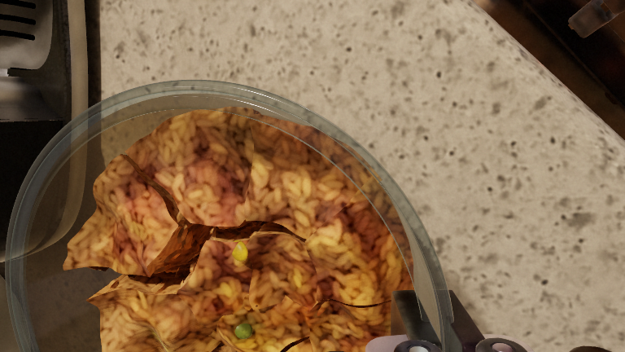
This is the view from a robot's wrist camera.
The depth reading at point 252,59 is two hundred forty-five millimetres.
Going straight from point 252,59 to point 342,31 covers forty-six millimetres.
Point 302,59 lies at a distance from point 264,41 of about twenty-one millimetres.
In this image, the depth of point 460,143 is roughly two hundred twenty-six millimetres.
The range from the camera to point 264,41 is two hundred forty-two millimetres.
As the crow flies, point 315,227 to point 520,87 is one hundred thirteen millimetres.
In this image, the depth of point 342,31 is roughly two hundred thirty-two millimetres.
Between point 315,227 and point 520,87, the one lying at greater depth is point 520,87.
